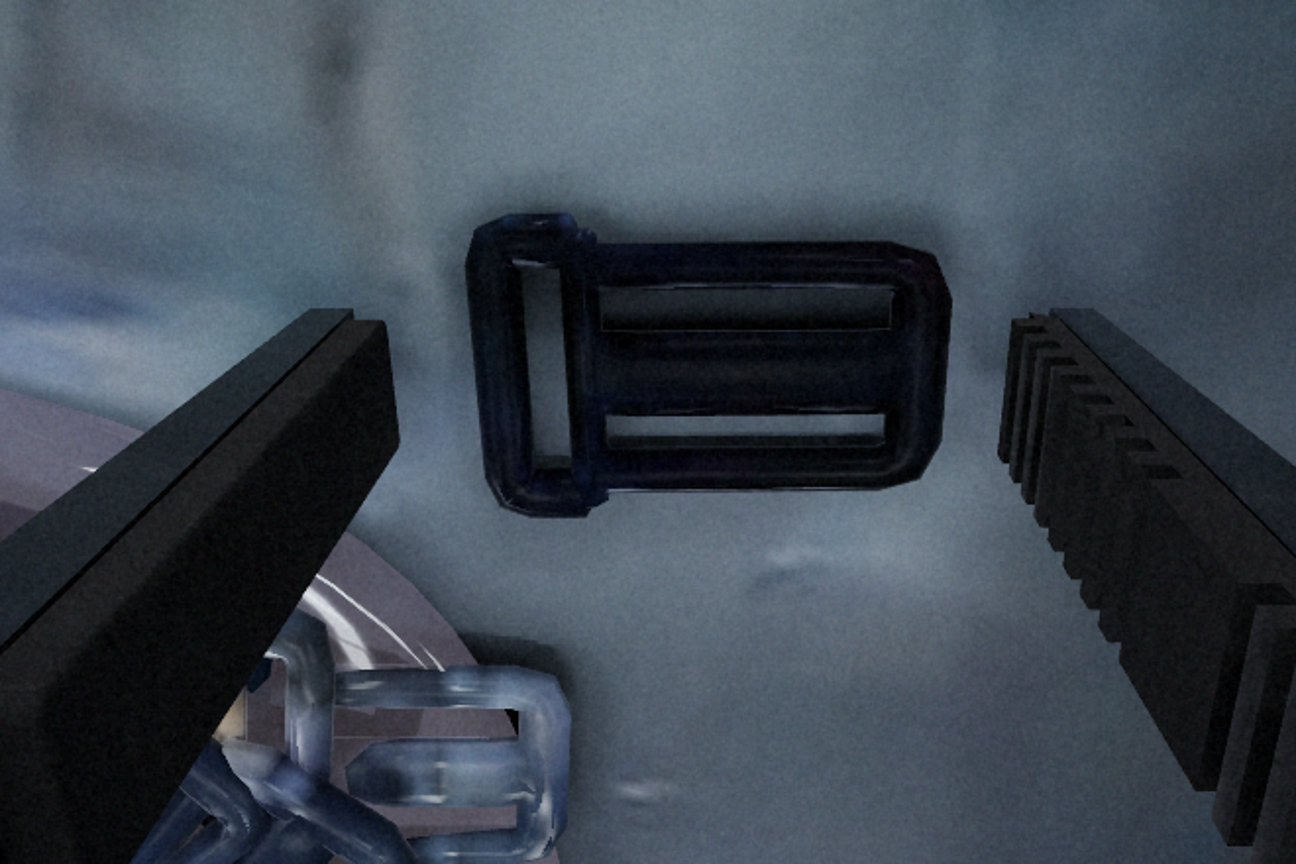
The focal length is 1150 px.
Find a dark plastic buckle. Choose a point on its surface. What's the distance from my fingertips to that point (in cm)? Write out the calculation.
Where the fingertips would meet: pixel (702, 381), depth ~ 9.8 cm
Dark plastic buckle: pixel (654, 370), depth ~ 10.5 cm
Ahead = object depth - fingertip depth = 10.5 - 9.8 = 0.7 cm
Right of the fingertips ~ -0.4 cm
Down from the fingertips ~ -0.2 cm
Straight-line distance = sqrt(ahead**2 + right**2 + down**2) = sqrt(0.7**2 + (-0.4)**2 + (-0.2)**2) = 0.8 cm
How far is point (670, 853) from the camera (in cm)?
13.4
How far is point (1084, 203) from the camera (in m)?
0.104
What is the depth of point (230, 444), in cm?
7.0
